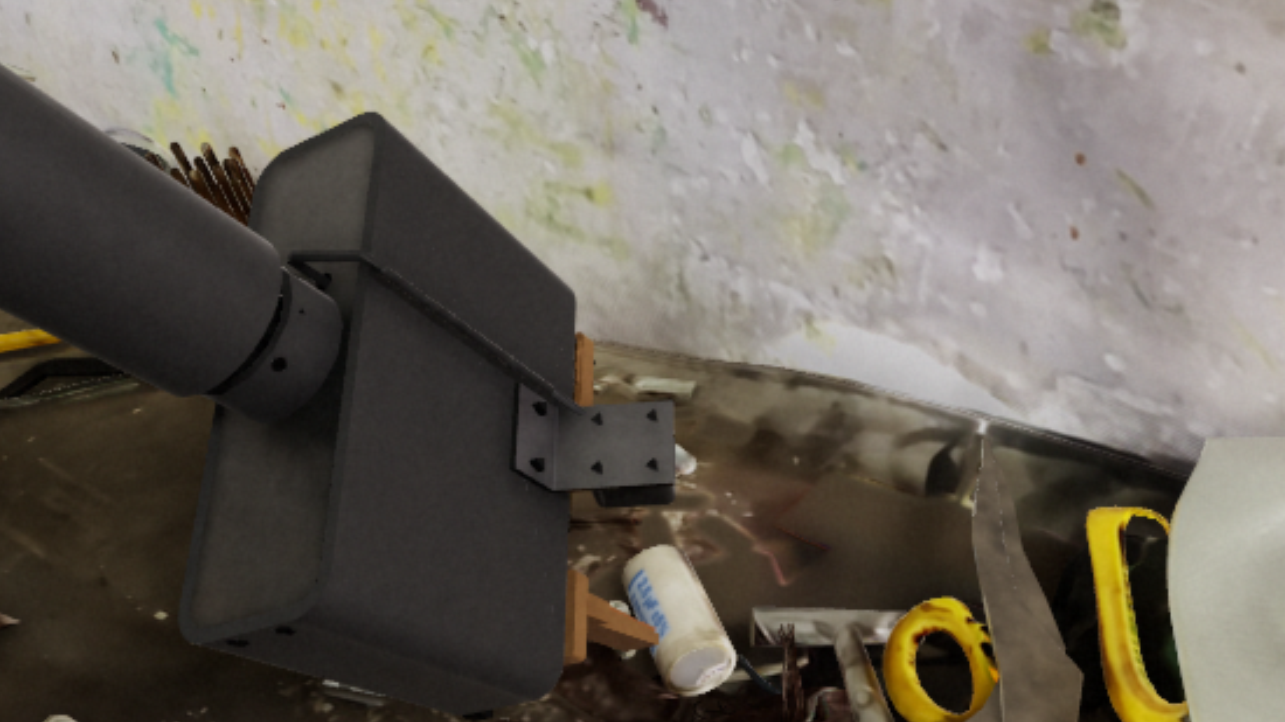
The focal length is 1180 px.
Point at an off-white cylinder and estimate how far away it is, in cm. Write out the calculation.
Location: (683, 604)
Edges: (642, 551), (710, 689)
Size in the image = √((710 − 642)² + (689 − 551)²) = 154 px
Physical size ≈ 6.3 cm
Depth = focal length × physical size ÷ size in the image = 1180 × 6.3 ÷ 154 = 48.3 cm
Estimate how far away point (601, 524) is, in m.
0.530
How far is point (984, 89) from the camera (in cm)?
45.9
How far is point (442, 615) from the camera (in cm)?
28.6
